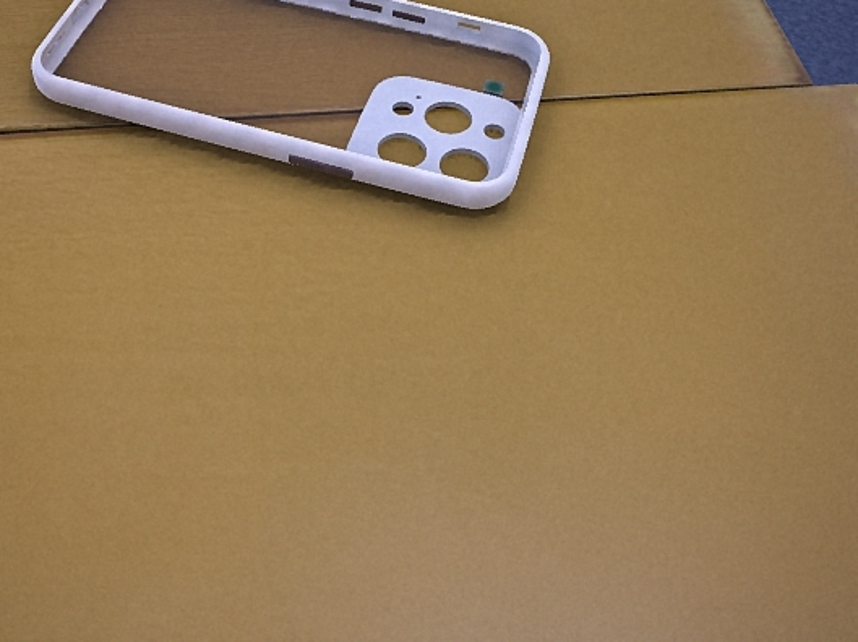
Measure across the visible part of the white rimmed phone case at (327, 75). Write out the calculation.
True span ≈ 15.4 cm
Edge pixels: (66, 10), (531, 127)
Span in pixels = √((531 − 66)² + (127 − 10)²) = 479 px
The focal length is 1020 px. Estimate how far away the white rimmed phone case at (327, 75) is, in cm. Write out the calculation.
Depth = focal length × true span / span in pixels = 1020 × 15.4 / 479 = 32.8 cm
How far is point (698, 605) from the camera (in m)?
0.22
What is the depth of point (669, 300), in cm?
27.4
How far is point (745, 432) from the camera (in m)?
0.25
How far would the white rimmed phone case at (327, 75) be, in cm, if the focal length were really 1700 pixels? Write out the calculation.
Depth = focal length × true span / span in pixels = 1700 × 15.4 / 479 = 54.7 cm
